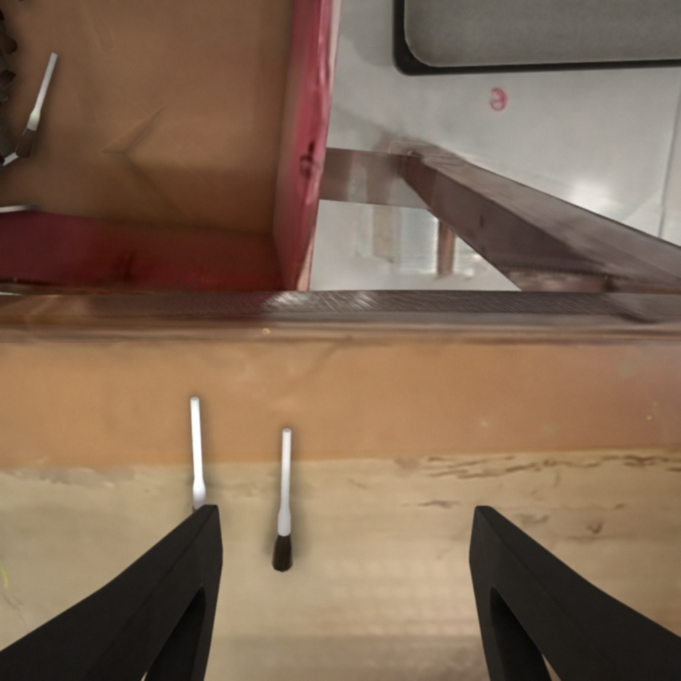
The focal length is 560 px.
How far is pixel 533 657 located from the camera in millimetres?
92

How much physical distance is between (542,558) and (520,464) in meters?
0.113

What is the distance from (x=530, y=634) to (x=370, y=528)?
126 mm

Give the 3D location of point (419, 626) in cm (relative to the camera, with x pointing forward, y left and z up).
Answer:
(22.2, -3.2, -11.3)

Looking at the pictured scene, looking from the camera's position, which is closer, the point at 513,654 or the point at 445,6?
the point at 513,654

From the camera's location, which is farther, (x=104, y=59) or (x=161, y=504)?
(x=104, y=59)

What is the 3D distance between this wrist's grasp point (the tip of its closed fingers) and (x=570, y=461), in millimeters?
111

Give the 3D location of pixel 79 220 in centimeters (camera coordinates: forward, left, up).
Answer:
(32.2, 15.0, 6.9)

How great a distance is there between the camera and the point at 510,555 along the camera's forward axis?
0.086 meters

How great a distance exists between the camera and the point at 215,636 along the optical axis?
22.3 centimetres

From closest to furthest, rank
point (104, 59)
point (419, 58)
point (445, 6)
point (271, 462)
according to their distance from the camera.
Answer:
1. point (271, 462)
2. point (104, 59)
3. point (445, 6)
4. point (419, 58)

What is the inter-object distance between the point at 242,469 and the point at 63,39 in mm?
243

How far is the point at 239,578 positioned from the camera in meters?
0.211

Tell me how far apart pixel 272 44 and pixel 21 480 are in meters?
0.231

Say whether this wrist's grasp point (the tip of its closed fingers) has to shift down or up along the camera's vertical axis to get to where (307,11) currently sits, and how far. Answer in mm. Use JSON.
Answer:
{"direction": "up", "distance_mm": 189}

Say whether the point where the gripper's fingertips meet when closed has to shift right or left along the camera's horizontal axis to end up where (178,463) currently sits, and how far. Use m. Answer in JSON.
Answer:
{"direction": "left", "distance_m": 0.056}

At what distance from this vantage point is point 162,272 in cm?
30.5

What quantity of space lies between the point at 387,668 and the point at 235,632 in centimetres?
6.5

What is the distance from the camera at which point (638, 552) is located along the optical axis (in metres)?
0.207

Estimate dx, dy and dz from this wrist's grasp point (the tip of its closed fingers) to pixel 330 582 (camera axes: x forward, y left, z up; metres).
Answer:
(0.101, 0.005, -0.054)

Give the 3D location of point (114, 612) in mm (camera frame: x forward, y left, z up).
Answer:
(67, 27, -33)

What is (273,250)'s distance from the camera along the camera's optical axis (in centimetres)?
32.1

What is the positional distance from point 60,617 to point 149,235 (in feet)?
0.920

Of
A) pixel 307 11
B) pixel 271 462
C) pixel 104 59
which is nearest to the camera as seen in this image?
pixel 271 462

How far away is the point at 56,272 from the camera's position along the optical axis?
0.299 m

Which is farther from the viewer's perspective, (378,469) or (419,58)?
(419,58)

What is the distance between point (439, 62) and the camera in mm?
614
